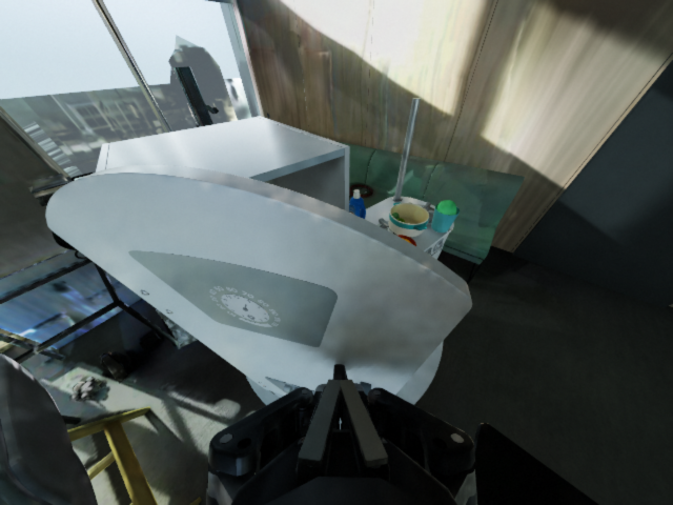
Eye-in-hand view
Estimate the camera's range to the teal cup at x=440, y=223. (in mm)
670 millimetres
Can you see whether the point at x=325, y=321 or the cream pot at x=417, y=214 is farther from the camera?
the cream pot at x=417, y=214
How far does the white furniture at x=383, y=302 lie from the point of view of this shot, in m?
0.094 metres
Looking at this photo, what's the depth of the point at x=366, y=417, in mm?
99 millimetres
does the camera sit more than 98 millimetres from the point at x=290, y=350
yes
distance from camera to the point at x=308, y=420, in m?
0.123 metres
